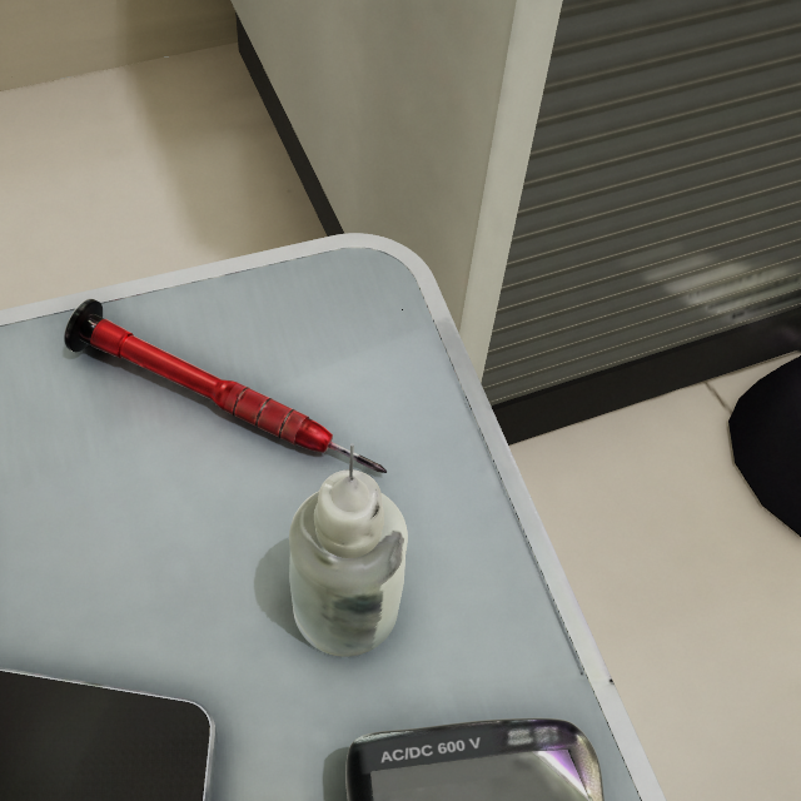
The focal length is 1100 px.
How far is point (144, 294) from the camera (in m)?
0.379
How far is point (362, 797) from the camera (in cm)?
26.4
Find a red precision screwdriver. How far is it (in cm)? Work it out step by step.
Pixel: (86, 312)
Edges: (69, 319), (325, 427)
Size in the image = √((325 − 69)² + (427 − 319)²) = 278 px
True size ≈ 8.9 cm
Distance from the camera = focal length × true size / size in the image = 1100 × 8.9 / 278 = 35.2 cm
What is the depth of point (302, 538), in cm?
27.6
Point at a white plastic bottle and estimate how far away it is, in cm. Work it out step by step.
Pixel: (372, 585)
Edges: (289, 572), (404, 576)
Size in the image = √((404 − 289)² + (576 − 572)²) = 115 px
True size ≈ 3.0 cm
Distance from the camera = focal length × true size / size in the image = 1100 × 3.0 / 115 = 28.7 cm
